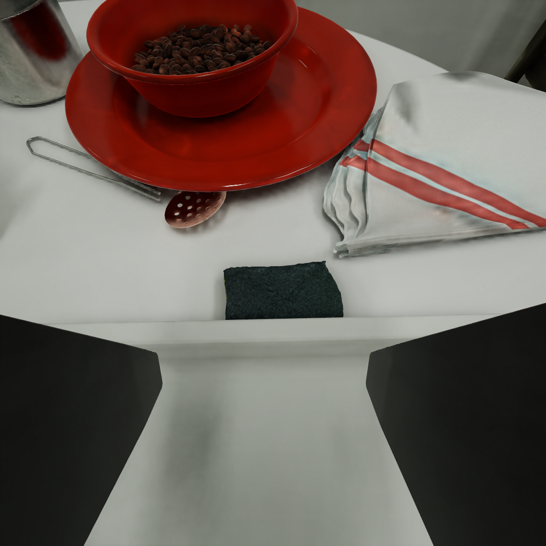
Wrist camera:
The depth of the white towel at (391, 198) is 19.7cm.
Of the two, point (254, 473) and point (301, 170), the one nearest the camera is point (254, 473).
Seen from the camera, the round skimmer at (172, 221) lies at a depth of 22.5cm.
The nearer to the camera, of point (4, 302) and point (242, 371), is point (242, 371).
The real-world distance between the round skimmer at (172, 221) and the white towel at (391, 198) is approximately 14.7cm.
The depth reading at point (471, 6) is 97.4cm.
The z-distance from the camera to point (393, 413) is 7.1cm.
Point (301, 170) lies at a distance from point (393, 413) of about 17.9cm.
